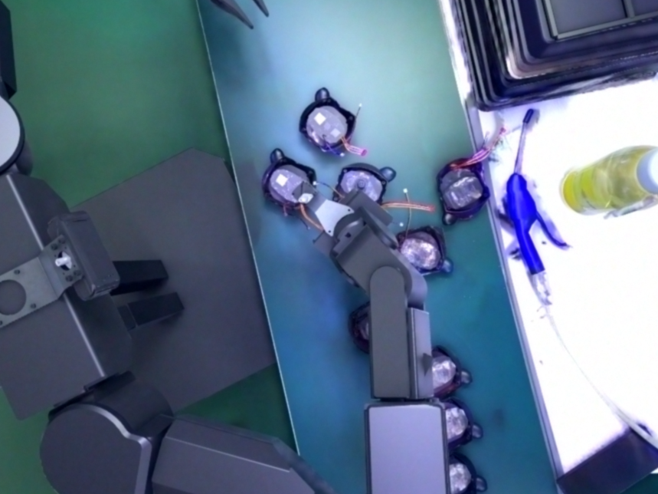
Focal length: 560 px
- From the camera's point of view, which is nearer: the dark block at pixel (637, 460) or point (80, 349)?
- point (80, 349)
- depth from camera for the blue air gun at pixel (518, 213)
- 911 millimetres
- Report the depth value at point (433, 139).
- 945 millimetres
